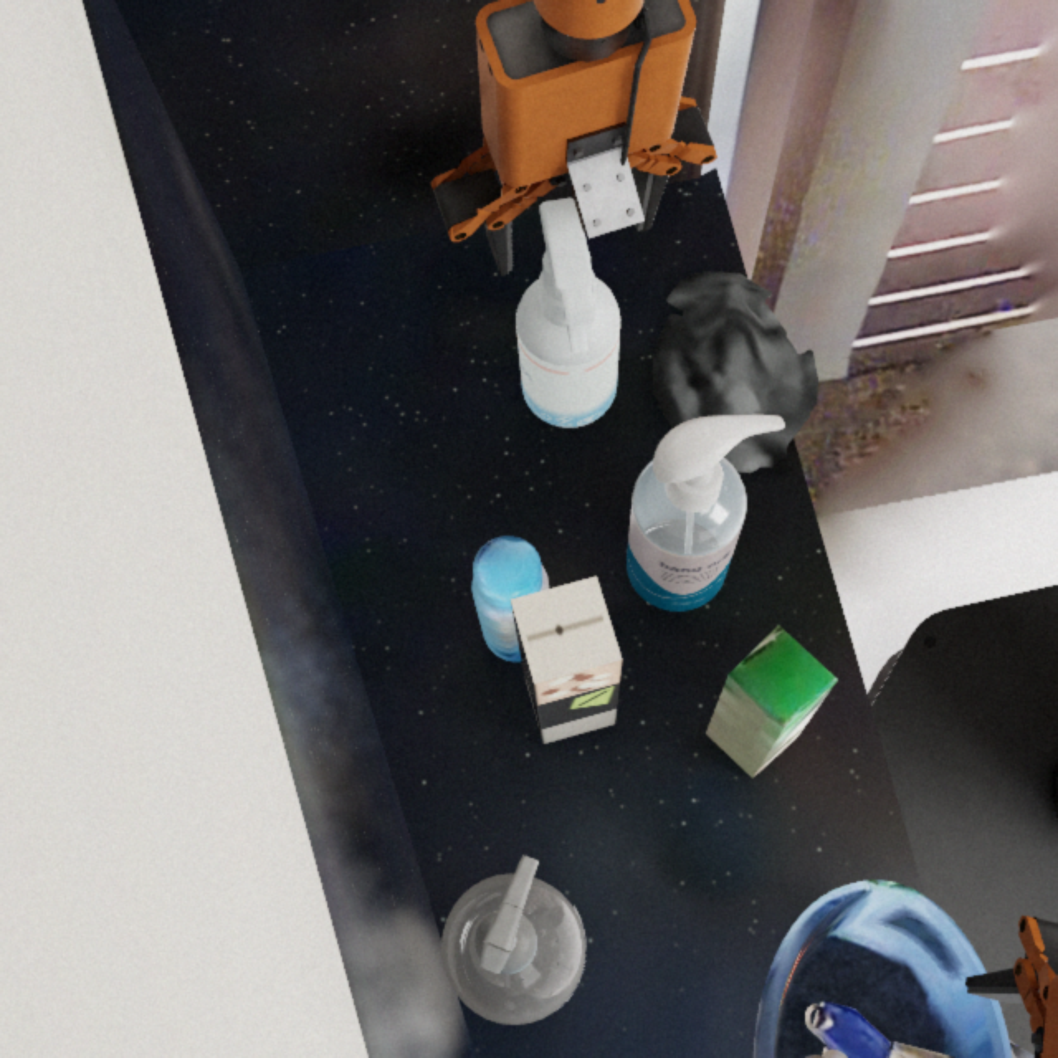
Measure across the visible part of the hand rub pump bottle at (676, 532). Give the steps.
Physical size: about 6.5 cm
Edges: (629, 528), (738, 538)
Size in pixels = sqrt((738 - 629)^2 + (538 - 528)^2) = 109 px
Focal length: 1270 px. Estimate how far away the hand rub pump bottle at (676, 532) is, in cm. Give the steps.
Depth = focal length * physical size / size in pixels = 1270 * 6.5 / 109 = 75.7 cm
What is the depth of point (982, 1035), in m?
0.670
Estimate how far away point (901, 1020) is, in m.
0.686
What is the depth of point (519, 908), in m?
0.606
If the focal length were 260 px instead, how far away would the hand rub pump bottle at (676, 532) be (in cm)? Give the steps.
Depth = focal length * physical size / size in pixels = 260 * 6.5 / 109 = 15.5 cm
